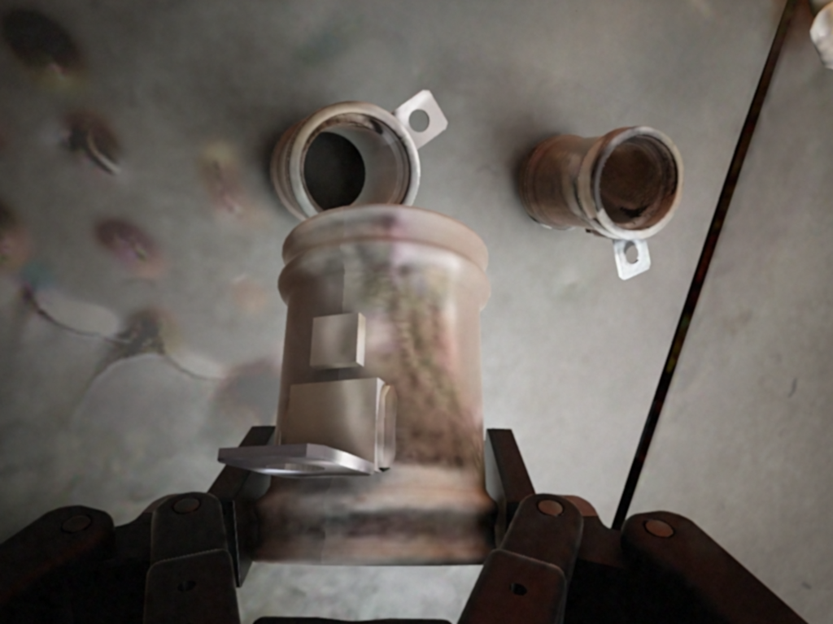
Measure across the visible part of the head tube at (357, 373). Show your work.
Real size ~ 7.9 cm
Edges: (357, 204), (357, 566)
Size in the image = 566 - 204 = 362 px
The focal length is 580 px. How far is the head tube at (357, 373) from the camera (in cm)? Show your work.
Distance from the camera = focal length * real size / size in the image = 580 * 7.9 / 362 = 12.7 cm
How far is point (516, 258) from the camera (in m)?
0.369
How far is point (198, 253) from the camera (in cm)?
30.8
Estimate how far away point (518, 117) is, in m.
0.350
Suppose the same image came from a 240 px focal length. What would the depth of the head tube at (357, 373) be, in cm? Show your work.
Distance from the camera = focal length * real size / size in the image = 240 * 7.9 / 362 = 5.2 cm
